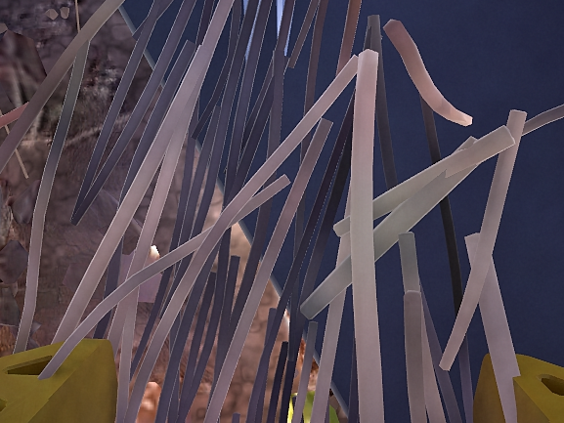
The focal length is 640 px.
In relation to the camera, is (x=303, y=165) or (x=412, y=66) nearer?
(x=412, y=66)

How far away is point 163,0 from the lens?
9.5cm

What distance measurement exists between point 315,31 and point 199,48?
0.017 m

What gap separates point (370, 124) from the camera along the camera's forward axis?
0.076 m

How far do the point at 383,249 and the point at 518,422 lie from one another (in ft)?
0.092

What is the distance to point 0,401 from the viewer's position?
0.074 meters

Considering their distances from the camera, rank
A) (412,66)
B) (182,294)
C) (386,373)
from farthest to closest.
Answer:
(386,373) > (182,294) > (412,66)

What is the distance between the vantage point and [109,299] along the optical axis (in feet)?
0.280

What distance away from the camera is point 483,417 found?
0.309ft

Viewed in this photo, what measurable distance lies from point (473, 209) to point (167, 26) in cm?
8.4

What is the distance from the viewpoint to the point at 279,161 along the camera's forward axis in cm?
8.9

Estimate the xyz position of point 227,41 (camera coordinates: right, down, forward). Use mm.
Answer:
(-13, -40, 151)

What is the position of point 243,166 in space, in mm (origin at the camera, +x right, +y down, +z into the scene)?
(-6, -7, 98)

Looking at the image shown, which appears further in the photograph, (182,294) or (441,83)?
(441,83)

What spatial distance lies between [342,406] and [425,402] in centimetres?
6.1

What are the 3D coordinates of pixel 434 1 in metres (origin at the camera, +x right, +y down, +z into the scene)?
(0.036, -0.050, 0.151)

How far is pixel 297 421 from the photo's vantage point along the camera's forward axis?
100 millimetres

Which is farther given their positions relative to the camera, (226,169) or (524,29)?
(524,29)

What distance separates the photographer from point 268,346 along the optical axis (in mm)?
101

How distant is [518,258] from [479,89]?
4.0cm

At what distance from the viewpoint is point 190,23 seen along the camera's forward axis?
151mm

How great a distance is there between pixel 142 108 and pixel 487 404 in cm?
6.7

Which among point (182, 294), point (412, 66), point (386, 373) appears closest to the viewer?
point (412, 66)
